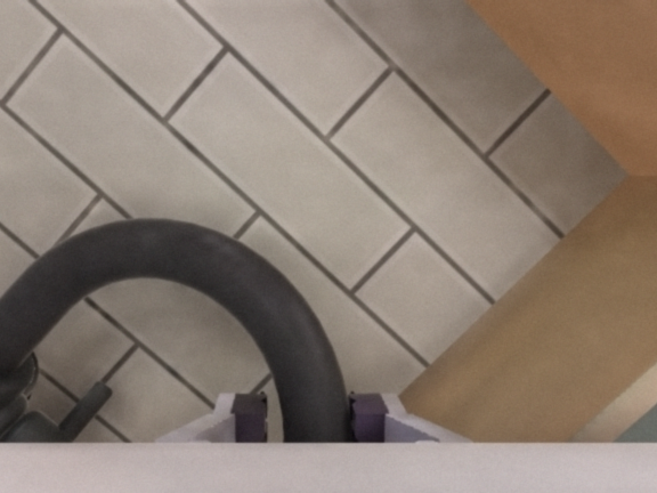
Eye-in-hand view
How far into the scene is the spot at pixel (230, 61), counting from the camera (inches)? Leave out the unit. 7.1
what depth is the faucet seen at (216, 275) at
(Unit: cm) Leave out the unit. 13.8
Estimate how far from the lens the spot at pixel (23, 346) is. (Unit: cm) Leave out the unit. 15.3
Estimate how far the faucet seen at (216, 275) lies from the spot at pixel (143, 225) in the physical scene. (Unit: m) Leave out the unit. 0.030
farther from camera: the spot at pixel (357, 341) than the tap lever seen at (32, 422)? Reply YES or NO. YES
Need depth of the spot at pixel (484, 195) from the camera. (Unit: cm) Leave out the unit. 19.7
